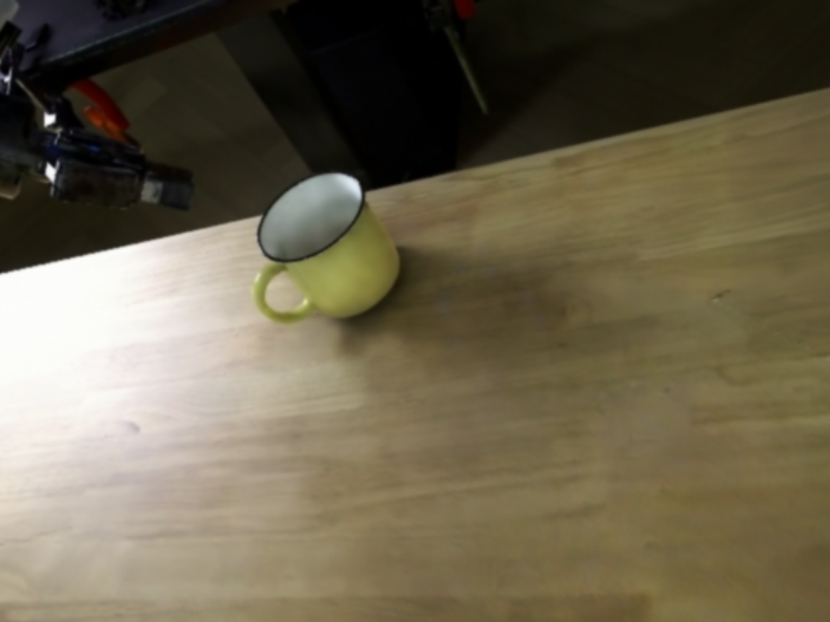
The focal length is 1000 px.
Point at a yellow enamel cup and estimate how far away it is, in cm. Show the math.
Pixel: (351, 237)
Endpoints: (252, 285), (380, 221)
Size in pixels = √((380 - 252)² + (285 - 221)²) = 143 px
Physical size ≈ 11.4 cm
Depth = focal length · physical size / size in pixels = 1000 · 11.4 / 143 = 79.7 cm
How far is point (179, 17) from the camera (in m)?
1.08
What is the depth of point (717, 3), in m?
1.92
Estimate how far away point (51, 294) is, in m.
1.06
